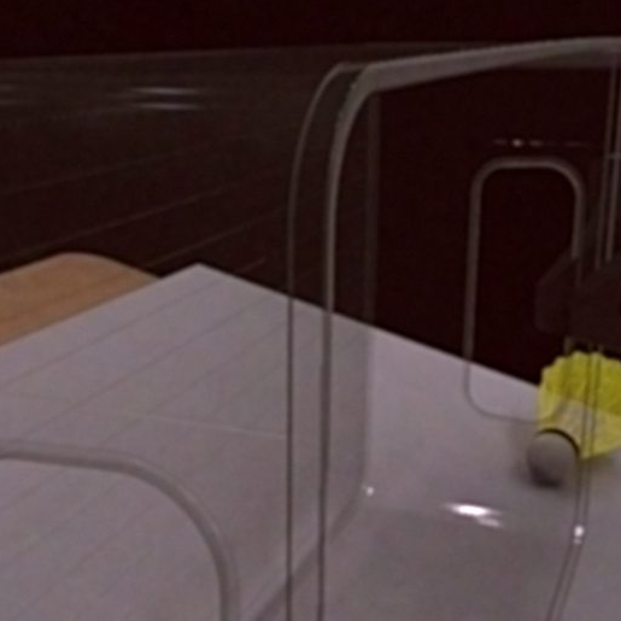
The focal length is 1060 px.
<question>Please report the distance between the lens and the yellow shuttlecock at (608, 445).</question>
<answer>In this image, the depth of the yellow shuttlecock at (608, 445) is roughly 0.60 meters.</answer>
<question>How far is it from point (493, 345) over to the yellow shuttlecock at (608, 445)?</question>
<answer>The distance separating point (493, 345) and the yellow shuttlecock at (608, 445) is roughly 1.10 meters.</answer>
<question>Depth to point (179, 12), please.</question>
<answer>In camera coordinates, point (179, 12) has a depth of 1.80 meters.</answer>
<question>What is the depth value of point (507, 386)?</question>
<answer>The image puts point (507, 386) at a depth of 0.69 meters.</answer>
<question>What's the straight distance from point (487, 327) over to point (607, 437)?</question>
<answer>A straight line from point (487, 327) to point (607, 437) would be 1.11 meters long.</answer>
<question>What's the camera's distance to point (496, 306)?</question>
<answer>The image puts point (496, 306) at a depth of 1.68 meters.</answer>
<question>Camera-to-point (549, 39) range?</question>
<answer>Point (549, 39) lies at roughly 1.58 meters from the camera.</answer>
